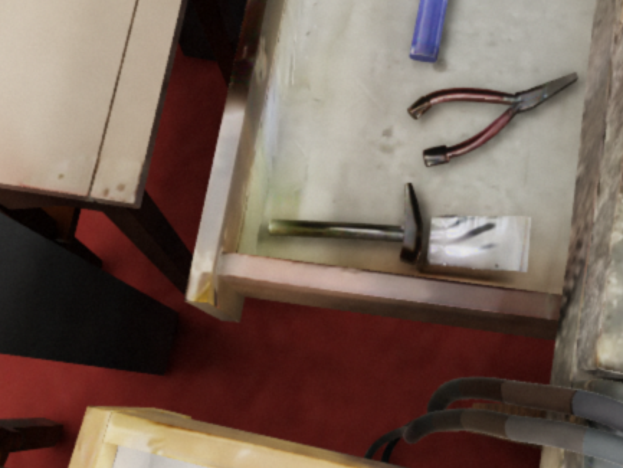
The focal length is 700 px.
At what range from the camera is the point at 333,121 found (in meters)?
0.585

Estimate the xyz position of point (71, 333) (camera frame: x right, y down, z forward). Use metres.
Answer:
(-0.268, 0.111, 0.784)

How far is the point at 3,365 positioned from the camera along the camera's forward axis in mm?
1259

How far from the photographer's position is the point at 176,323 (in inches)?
49.46

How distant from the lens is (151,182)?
1.330 meters

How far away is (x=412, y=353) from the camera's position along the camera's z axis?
124.1 centimetres

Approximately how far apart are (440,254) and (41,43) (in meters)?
0.526

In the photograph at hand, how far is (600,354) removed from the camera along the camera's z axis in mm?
340

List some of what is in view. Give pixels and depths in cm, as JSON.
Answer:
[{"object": "dark red handled pliers", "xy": [417, 108], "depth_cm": 56.9}, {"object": "dark hose", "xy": [501, 390], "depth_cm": 36.7}, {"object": "hammer", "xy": [407, 249], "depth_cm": 53.6}, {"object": "blue lighter", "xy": [429, 39], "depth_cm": 58.1}, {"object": "small plastic packet", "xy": [485, 252], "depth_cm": 54.1}]

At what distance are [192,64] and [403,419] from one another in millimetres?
786

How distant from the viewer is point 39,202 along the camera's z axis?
2.724 ft

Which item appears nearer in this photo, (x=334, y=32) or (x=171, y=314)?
(x=334, y=32)

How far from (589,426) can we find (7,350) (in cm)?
51.5

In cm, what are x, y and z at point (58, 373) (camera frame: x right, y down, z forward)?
(-45.1, 24.9, 125.2)

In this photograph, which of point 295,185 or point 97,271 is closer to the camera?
point 295,185

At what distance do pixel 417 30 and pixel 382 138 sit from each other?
97 millimetres

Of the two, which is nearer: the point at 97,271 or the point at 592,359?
the point at 592,359

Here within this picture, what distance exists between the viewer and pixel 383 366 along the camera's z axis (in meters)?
1.237
